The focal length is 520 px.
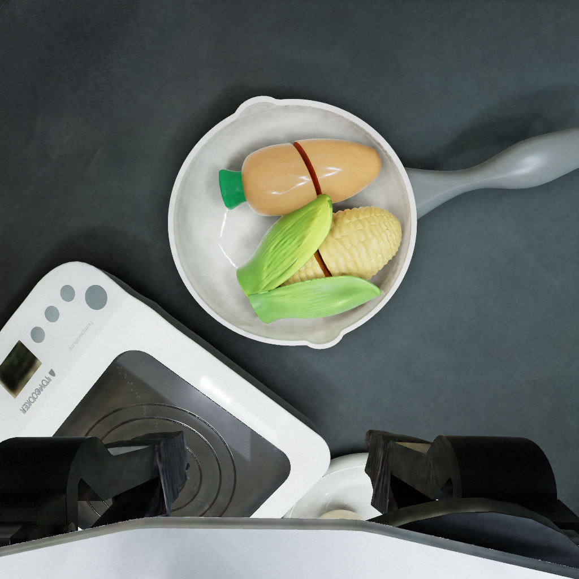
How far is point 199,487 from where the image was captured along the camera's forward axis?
29.0 cm

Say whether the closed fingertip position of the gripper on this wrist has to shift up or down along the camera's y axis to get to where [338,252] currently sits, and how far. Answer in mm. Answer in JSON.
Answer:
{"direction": "up", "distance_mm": 74}

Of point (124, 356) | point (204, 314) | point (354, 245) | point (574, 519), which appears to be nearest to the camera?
point (574, 519)

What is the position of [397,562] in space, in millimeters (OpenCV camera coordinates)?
(14, 35, 67)

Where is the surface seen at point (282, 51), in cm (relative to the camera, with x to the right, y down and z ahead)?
(-0.3, -11.7, 25.7)

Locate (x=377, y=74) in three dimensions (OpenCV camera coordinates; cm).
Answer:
(4.4, -10.6, 26.0)

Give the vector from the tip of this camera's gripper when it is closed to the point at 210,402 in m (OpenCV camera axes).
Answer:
(-0.037, 0.003, 0.089)

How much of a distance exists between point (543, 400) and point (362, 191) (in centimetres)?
16.8

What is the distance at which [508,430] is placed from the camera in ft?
1.044

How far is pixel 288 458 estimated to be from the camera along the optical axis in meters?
0.285

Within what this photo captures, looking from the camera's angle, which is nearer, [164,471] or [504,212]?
[164,471]

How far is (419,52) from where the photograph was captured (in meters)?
0.257

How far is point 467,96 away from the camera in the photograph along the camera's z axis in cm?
26.3

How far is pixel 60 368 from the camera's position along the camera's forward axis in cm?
27.2

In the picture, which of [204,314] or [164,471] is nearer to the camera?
[164,471]

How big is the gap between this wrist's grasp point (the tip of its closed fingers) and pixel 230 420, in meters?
0.097

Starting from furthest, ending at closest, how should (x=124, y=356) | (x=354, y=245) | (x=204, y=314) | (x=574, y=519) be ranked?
(x=204, y=314), (x=124, y=356), (x=354, y=245), (x=574, y=519)

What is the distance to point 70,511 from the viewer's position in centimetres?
10.9

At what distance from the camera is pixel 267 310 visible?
0.257m

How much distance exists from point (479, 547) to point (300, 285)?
179mm

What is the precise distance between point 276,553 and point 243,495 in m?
0.241

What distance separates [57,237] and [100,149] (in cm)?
5.4

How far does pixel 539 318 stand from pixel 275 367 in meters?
0.153

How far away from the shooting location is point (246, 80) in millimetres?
261

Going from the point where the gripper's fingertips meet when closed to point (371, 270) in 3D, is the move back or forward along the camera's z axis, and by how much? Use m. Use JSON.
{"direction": "forward", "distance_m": 0.061}

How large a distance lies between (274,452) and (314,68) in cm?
20.0

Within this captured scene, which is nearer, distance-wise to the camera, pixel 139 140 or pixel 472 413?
pixel 139 140
